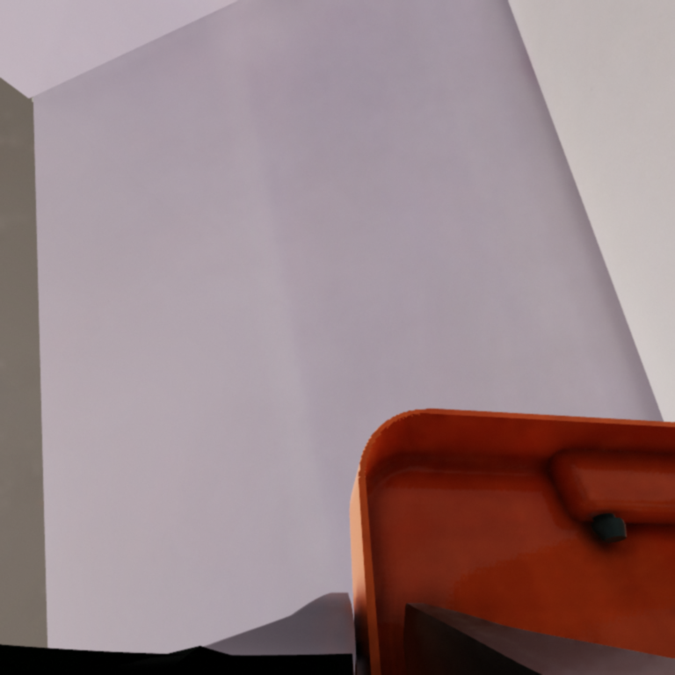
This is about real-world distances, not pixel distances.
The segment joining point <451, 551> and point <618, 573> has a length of 48 millimeters.
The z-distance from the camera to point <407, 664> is 78 millimeters.
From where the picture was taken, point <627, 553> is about 106 millimeters away.
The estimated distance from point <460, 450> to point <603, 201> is 458 millimeters.
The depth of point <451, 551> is 101 millimeters.
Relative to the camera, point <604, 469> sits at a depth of 114 millimeters.
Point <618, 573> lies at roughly 102 millimeters from the camera.
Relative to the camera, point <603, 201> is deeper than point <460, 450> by 309 millimeters.
